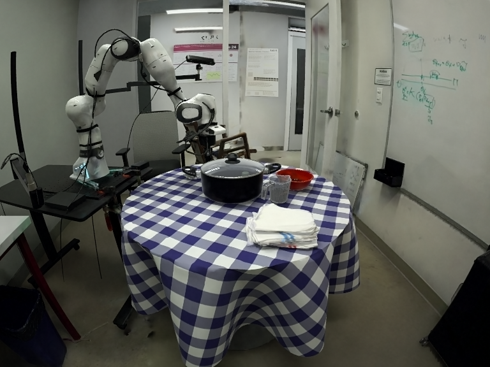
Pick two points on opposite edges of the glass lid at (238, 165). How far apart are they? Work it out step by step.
Physical size ≈ 24.4 cm
Edges: (201, 165), (263, 165)
Apparent size = 263 − 201 = 62 px
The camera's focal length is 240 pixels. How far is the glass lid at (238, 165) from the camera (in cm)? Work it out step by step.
Depth = focal length × physical size ÷ apparent size = 240 × 24.4 ÷ 62 = 94.5 cm
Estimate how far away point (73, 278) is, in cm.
132.7
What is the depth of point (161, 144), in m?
2.167
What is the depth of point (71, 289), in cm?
122.3
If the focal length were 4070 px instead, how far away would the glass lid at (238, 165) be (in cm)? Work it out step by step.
Depth = focal length × physical size ÷ apparent size = 4070 × 24.4 ÷ 62 = 1601.7 cm
